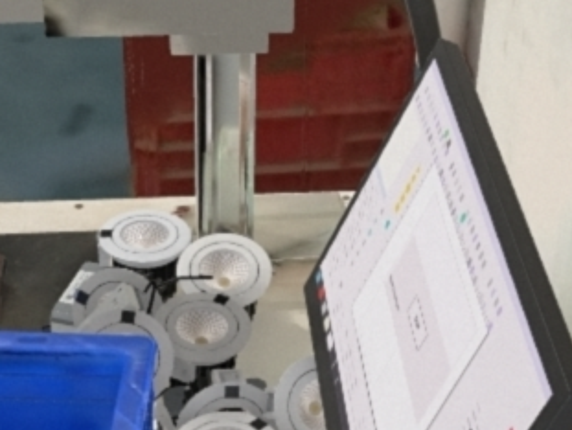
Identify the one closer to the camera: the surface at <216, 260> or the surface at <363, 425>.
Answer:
the surface at <363, 425>
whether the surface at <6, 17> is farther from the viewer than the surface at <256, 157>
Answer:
no
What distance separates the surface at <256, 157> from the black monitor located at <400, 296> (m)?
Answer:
1.766 meters
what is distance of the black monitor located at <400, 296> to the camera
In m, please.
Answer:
1.117 meters
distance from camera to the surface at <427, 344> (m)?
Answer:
1.046 meters
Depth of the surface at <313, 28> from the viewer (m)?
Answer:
2.739 meters
